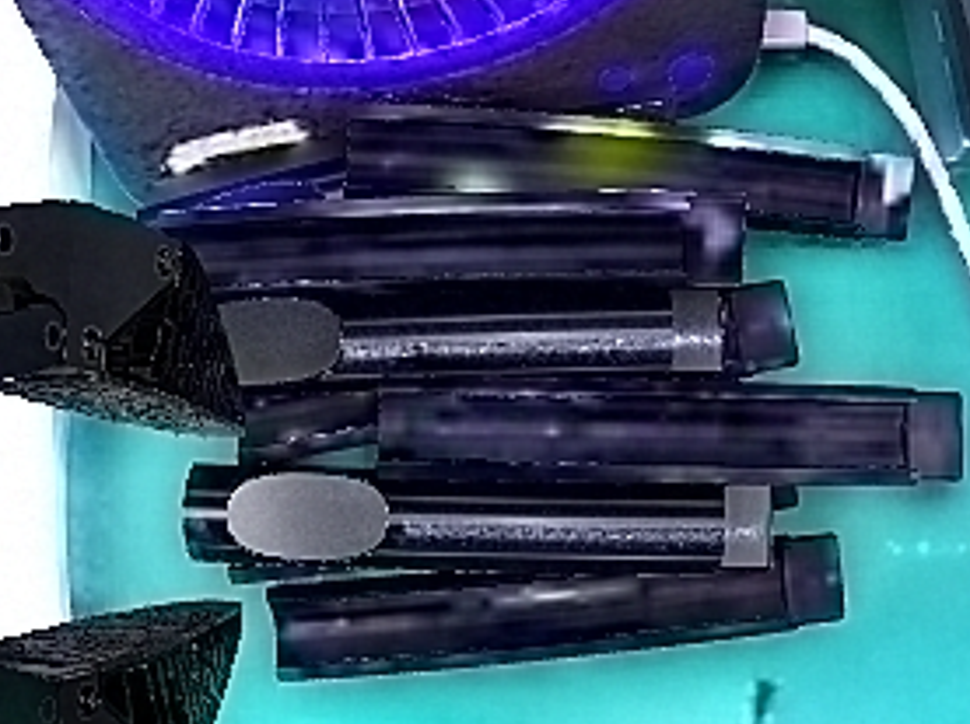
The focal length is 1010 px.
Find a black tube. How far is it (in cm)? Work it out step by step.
Position in the image: (239, 505)
Edge pixels: (182, 510), (773, 534)
Apparent span = sqrt((773 - 182)^2 + (534 - 510)^2) = 591 px
Real span: about 13.0 cm
Distance from the camera = focal length * real span / apparent span = 1010 * 13.0 / 591 = 22.2 cm
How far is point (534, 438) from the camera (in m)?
0.219
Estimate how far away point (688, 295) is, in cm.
22.2
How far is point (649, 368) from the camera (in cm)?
22.0
